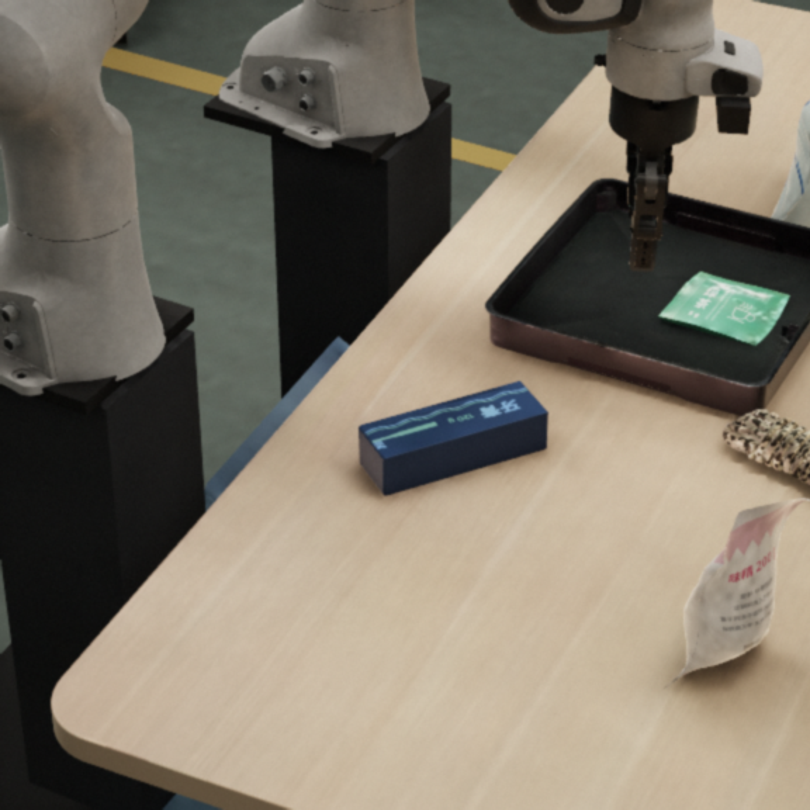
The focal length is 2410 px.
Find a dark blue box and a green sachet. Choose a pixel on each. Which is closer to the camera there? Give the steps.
Dark blue box: at (478, 428), depth ≈ 202.9 cm
Green sachet: at (716, 315), depth ≈ 223.3 cm
Comparison: 202.9 < 223.3
Closer to the camera: dark blue box
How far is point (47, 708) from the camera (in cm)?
237.6
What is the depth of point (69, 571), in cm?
224.8
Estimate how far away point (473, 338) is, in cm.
221.2
